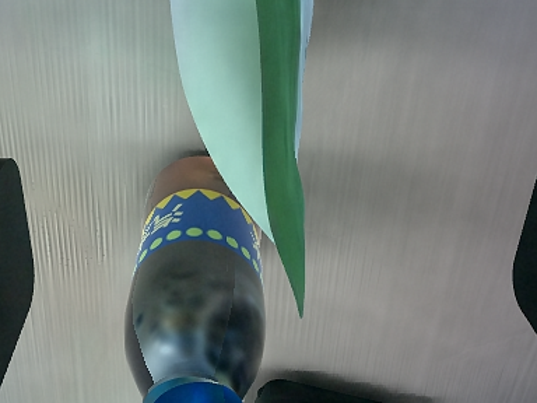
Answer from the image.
lateral offset of the cola bottle near [190, 241] from the gripper fingers? I need it in mm.
15 millimetres left

How far are the pincers' tips from pixel [369, 349]?
A. 160 millimetres B. 328 millimetres C. 229 millimetres
B. 328 millimetres

lateral delta fingertips to pixel [416, 114]
A. 91 millimetres right B. 91 millimetres left
A. 91 millimetres right

